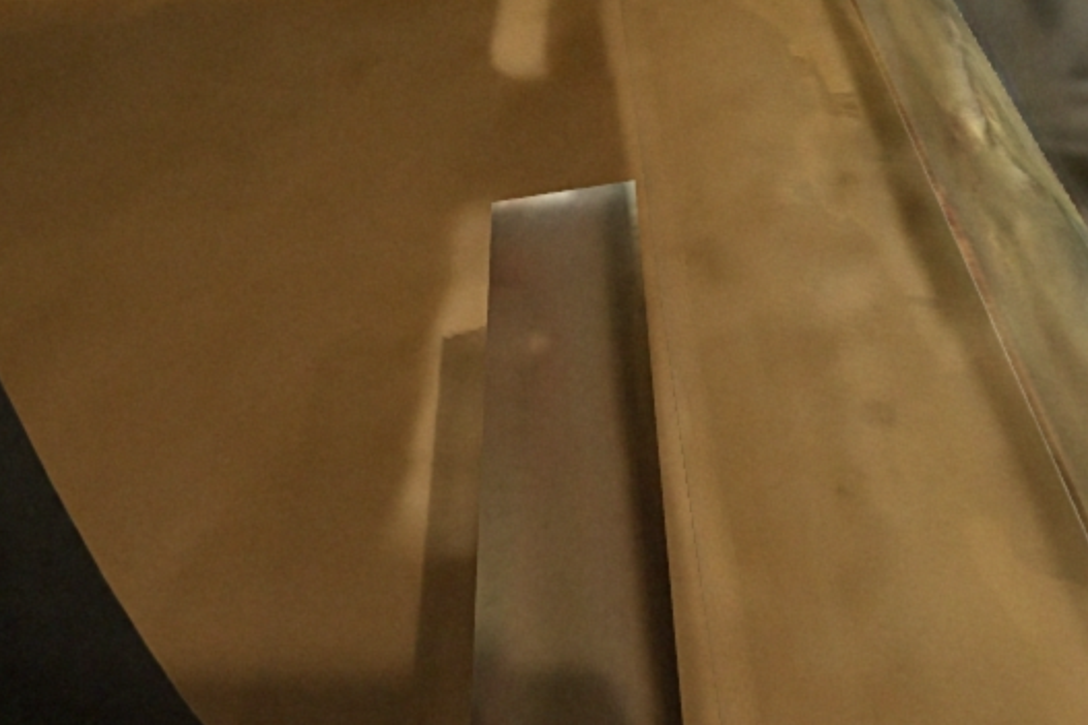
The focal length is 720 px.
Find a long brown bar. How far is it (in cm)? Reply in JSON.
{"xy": [548, 345], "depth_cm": 14.3}
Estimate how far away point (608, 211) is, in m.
0.163
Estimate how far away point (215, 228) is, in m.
0.248
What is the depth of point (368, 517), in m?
0.192
